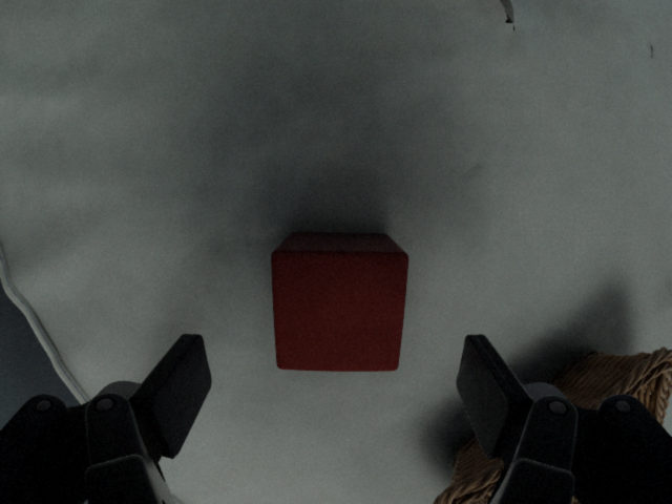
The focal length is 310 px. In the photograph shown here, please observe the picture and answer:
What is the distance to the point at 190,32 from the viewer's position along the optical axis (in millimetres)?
133

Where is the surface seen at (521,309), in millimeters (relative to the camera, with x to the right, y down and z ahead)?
(114, 35, 167)

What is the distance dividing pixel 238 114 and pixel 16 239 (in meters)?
0.21

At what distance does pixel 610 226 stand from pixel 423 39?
0.17 meters

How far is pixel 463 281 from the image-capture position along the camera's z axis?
0.16 m

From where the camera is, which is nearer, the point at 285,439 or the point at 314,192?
the point at 314,192

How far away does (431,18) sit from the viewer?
13.3 cm

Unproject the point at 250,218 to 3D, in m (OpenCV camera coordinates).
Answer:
(-0.044, -0.017, 0.156)

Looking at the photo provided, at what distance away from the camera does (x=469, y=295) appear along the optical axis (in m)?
0.17

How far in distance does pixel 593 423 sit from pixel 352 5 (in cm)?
19.9

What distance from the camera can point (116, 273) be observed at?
163 millimetres

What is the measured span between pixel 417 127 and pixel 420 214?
0.147 ft

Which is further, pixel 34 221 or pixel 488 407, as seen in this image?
pixel 34 221

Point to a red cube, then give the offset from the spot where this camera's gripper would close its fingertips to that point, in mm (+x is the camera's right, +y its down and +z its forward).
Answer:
[354, 278], offset (8, -24, 2)

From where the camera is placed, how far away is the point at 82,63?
132 millimetres

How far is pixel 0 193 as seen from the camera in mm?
148

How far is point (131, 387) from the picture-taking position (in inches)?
2.56

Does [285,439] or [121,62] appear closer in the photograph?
[121,62]
